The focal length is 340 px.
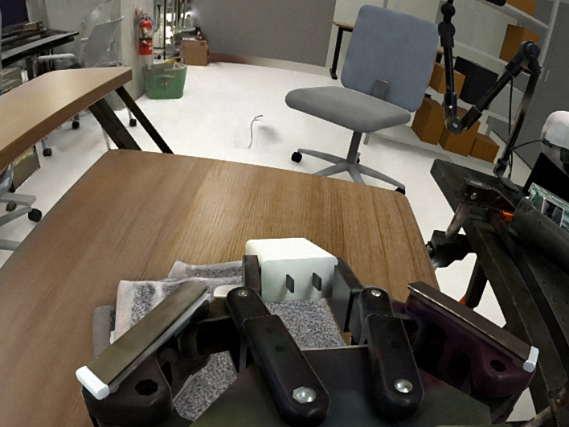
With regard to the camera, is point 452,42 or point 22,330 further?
point 452,42

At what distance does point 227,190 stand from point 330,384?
356 mm

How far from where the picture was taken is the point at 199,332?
11.1 cm

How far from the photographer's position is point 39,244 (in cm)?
29.2

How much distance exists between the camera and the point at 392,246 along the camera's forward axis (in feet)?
1.255

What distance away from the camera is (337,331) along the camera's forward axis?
24.3cm

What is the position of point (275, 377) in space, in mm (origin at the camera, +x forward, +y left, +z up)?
(75, 1, -39)

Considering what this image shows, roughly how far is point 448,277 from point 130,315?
1.533 m

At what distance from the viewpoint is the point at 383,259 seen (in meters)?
0.361

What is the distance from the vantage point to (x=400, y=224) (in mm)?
422

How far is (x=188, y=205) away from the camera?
38.3 cm

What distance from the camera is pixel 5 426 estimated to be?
146mm

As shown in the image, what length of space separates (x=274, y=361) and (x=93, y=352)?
0.205 m

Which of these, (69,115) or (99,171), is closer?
(69,115)

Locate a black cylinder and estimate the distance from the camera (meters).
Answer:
(568, 256), 0.282 meters

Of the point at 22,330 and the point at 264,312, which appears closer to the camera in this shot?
the point at 264,312

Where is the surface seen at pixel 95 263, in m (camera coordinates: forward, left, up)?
(0.288, 0.178, -0.045)

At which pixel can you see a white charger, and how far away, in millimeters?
[292,270], 154 millimeters

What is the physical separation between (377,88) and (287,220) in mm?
1649
